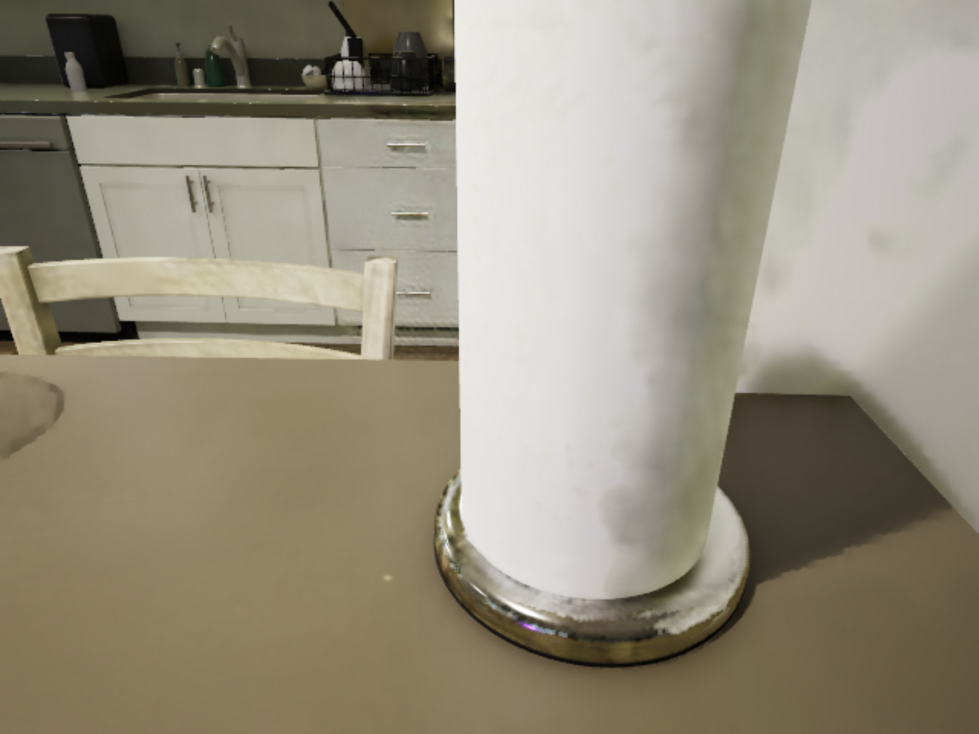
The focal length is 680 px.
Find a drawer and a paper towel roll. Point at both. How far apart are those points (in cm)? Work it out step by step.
Drawer: at (415, 144), depth ≈ 227.3 cm
Paper towel roll: at (626, 133), depth ≈ 23.2 cm
Gap across the image ≈ 72.6 cm
Depth gap = 227.3 - 23.2 = 204.1 cm
Total distance = sqrt(gap across the image^2 + depth gap^2) = sqrt(72.6^2 + 204.1^2) = 216.6 cm
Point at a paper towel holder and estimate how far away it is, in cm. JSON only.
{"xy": [462, 569], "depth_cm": 35.3}
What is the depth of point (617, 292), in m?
0.258
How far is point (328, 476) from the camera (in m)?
0.457
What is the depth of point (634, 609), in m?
0.326
